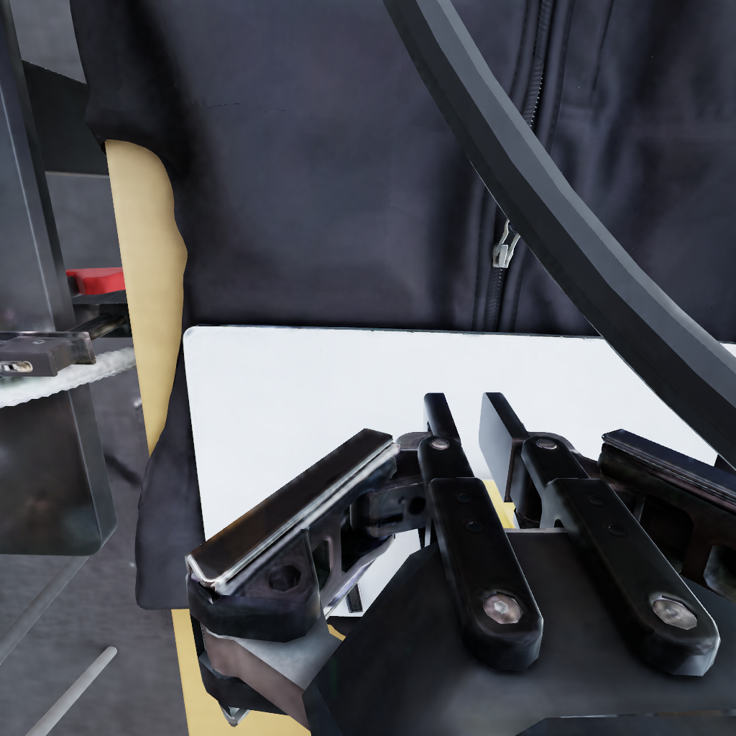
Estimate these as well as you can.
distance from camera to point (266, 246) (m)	0.22
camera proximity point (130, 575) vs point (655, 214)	point (655, 214)
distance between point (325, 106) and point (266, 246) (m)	0.06
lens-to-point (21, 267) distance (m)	0.26
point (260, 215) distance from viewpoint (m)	0.21
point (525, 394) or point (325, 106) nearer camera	point (325, 106)
